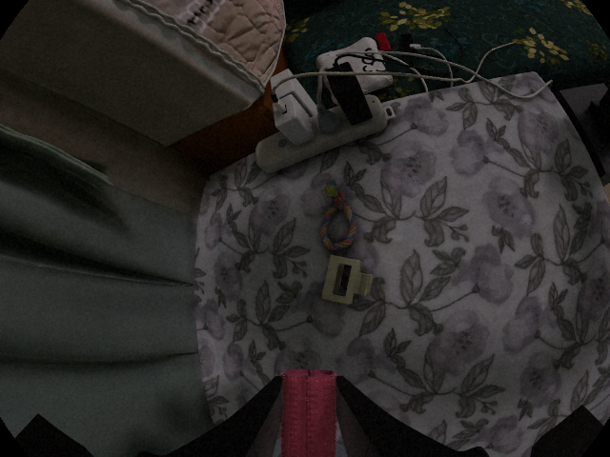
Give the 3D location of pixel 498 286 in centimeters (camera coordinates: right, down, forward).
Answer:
(20.9, 6.2, 20.5)

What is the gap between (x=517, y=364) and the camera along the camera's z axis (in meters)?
0.172

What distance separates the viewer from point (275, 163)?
0.340 metres

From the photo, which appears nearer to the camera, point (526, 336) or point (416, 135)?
point (526, 336)

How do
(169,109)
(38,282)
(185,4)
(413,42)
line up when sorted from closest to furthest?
(38,282), (185,4), (169,109), (413,42)

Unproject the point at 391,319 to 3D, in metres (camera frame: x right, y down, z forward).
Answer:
(0.097, 0.102, 0.253)

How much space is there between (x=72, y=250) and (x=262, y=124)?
1.050 feet

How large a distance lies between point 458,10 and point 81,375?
3.138 feet

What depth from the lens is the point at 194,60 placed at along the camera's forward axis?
21.5 cm

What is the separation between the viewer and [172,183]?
15.75 inches

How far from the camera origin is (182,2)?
168 millimetres

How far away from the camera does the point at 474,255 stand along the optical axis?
0.225 m

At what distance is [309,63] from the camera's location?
477 mm

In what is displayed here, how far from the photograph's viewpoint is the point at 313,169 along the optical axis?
0.337 m

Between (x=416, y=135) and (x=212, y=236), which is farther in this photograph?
(x=212, y=236)

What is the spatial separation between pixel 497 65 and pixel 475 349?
1.557ft

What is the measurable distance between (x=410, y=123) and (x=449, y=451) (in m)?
0.332

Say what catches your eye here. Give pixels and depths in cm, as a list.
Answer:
- white power strip (294,126): 28.1 cm
- rainbow hair tie (331,191): 27.1 cm
